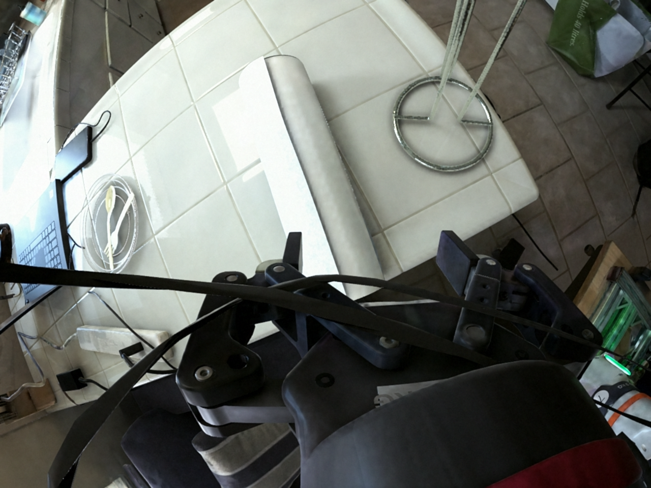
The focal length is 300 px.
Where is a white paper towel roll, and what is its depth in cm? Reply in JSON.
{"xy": [328, 224], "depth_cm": 27.7}
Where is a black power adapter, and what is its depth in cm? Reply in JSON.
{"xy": [65, 378], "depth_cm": 45.8}
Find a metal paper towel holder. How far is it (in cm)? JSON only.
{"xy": [451, 61], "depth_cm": 19.3}
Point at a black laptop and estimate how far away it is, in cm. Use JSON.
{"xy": [47, 224], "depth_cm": 46.2}
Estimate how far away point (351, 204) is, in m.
0.292
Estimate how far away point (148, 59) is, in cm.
42.0
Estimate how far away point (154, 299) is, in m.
0.418
